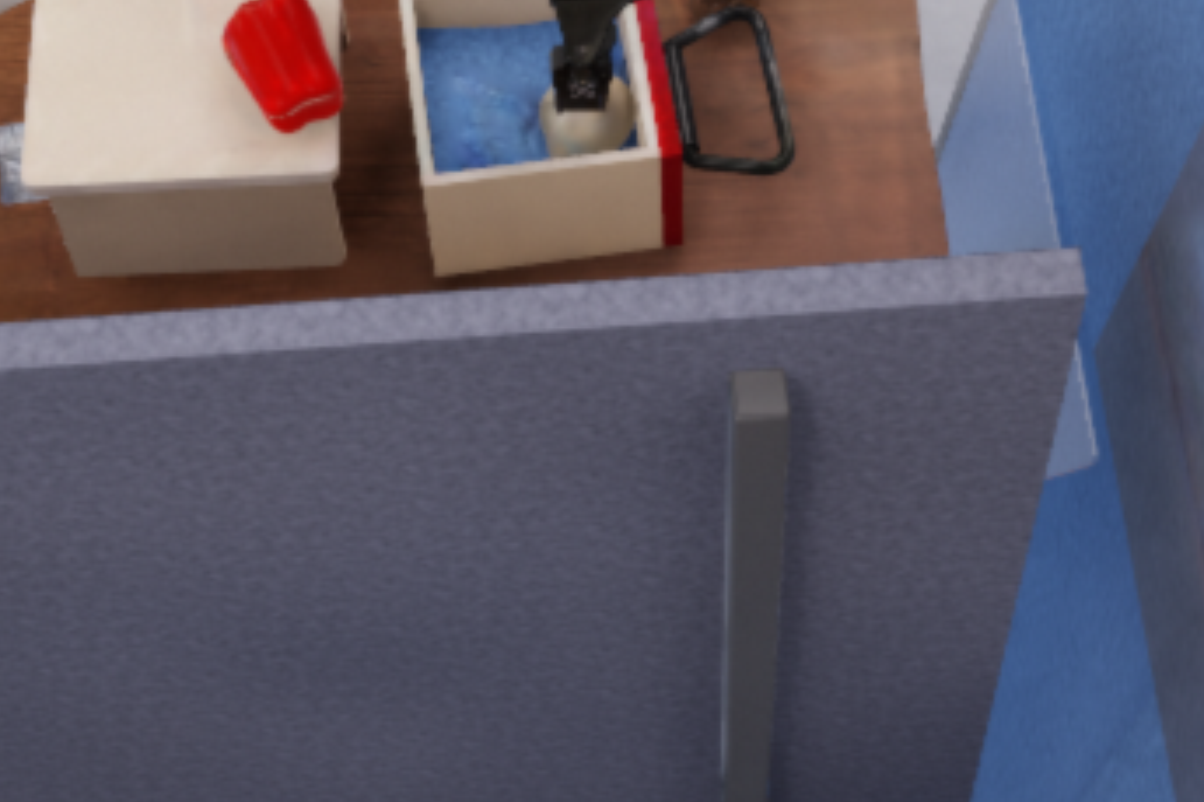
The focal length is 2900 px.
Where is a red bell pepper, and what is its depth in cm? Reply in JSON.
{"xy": [285, 78], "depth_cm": 133.7}
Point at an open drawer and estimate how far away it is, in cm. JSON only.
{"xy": [603, 218], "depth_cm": 140.4}
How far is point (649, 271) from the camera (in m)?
1.427
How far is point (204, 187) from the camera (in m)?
1.361
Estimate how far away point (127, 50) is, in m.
1.397
